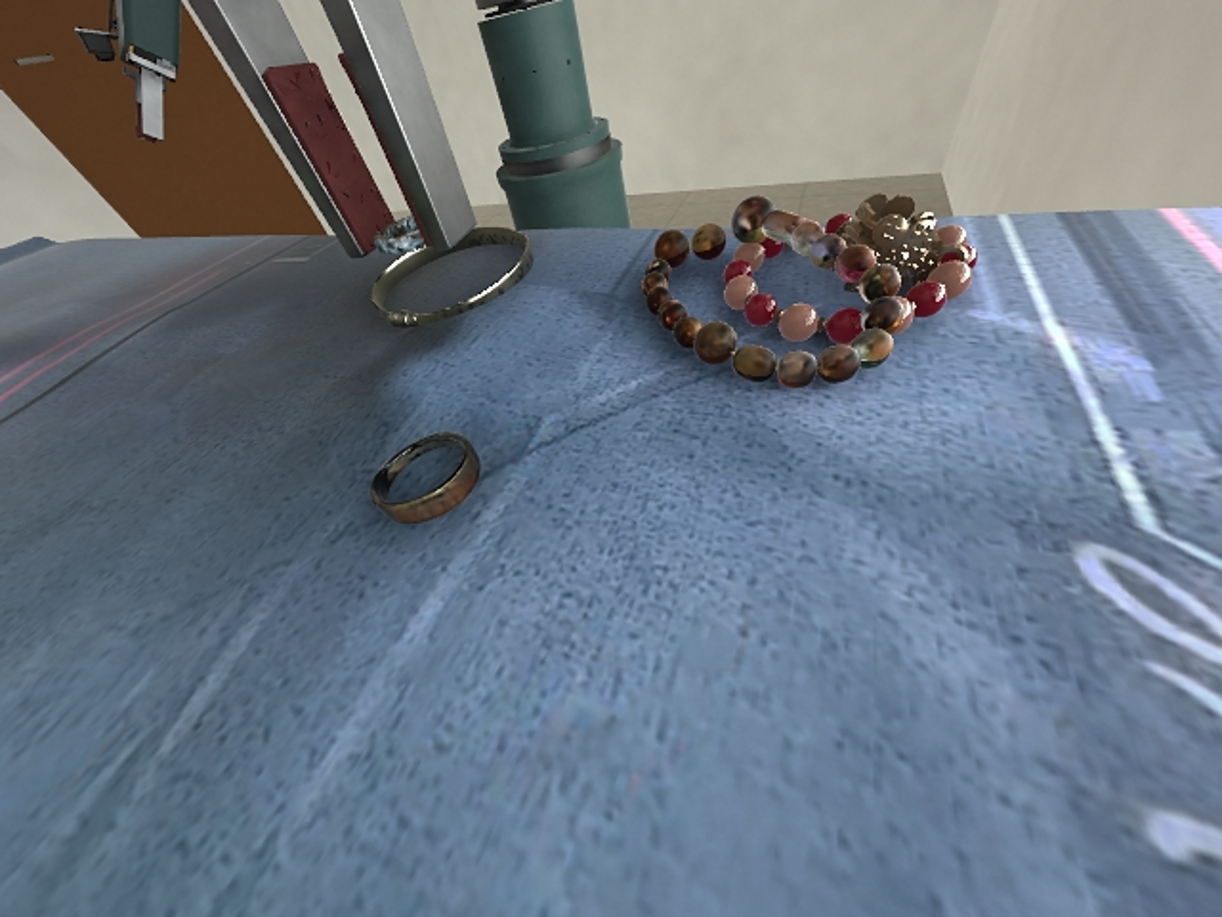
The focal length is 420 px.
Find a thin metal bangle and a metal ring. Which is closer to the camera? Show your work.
Thin metal bangle: at (491, 293), depth ~ 13.2 cm
Metal ring: at (461, 476), depth ~ 8.0 cm
Depths: 8.0 < 13.2
Closer: metal ring
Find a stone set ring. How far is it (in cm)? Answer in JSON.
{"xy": [400, 228], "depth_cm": 13.0}
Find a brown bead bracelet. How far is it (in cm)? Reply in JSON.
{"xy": [823, 247], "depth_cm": 9.5}
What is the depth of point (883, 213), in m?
0.103
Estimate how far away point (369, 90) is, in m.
0.092
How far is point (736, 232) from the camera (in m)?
0.117
